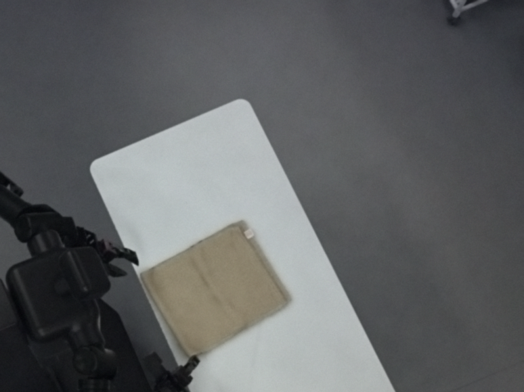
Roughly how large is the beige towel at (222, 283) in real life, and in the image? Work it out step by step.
True size ≈ 39.8 cm
Edges: (163, 318), (266, 258)
Size in pixels = √((266 − 163)² + (318 − 258)²) = 119 px
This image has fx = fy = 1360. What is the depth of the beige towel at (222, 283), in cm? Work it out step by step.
Distance = focal length × true size / size in pixels = 1360 × 39.8 / 119 = 454.9 cm
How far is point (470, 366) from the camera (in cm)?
520.4
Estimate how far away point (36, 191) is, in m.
5.481
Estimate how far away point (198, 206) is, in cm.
460.1
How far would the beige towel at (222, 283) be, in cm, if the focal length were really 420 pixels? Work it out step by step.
Distance = focal length × true size / size in pixels = 420 × 39.8 / 119 = 140.5 cm
